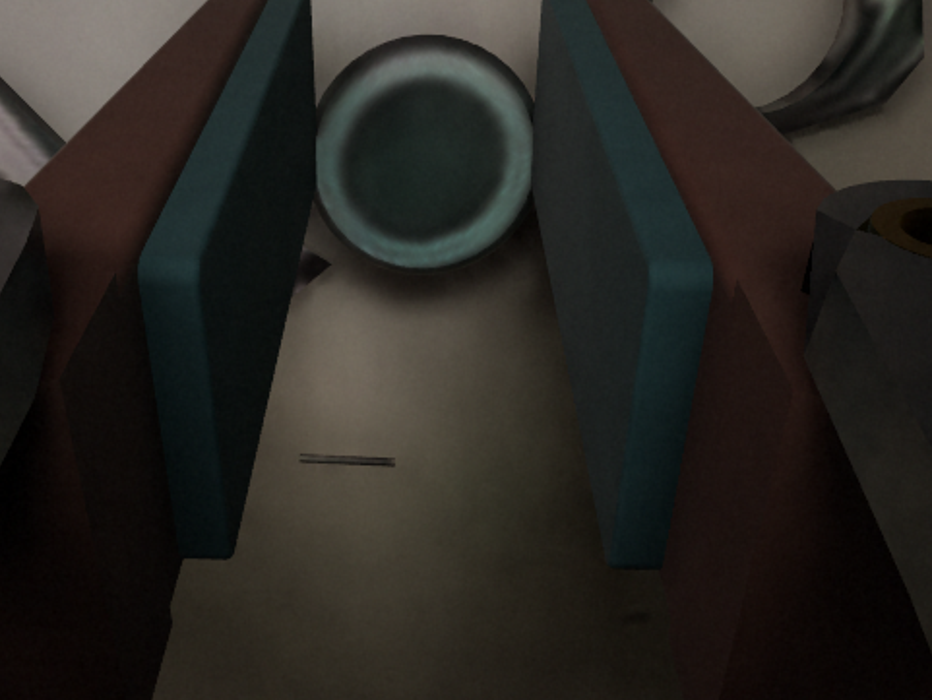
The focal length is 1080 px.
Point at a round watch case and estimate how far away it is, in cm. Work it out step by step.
Location: (433, 127)
Edge pixels: (424, 35), (424, 275)
Size in the image = 275 - 35 = 240 px
Actual size ~ 2.4 cm
Distance from the camera = focal length * actual size / size in the image = 1080 * 2.4 / 240 = 10.8 cm
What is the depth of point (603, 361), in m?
0.064
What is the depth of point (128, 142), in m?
0.064
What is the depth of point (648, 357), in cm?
5.4
